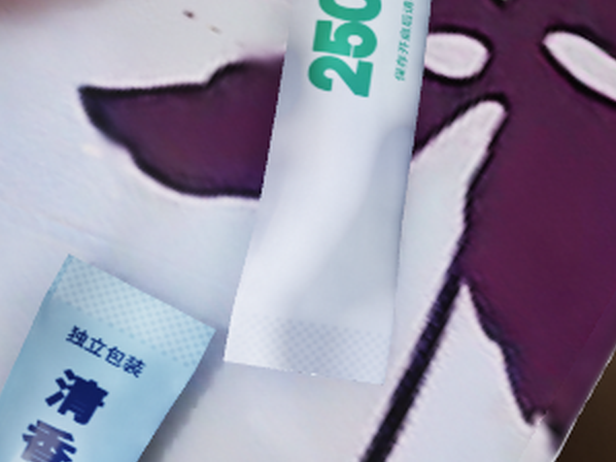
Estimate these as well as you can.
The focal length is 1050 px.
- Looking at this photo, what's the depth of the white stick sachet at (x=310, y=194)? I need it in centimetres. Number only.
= 15.2
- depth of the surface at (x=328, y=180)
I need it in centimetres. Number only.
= 15.2
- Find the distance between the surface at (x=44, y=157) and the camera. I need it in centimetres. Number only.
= 16.0
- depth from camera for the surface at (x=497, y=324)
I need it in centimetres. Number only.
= 15.3
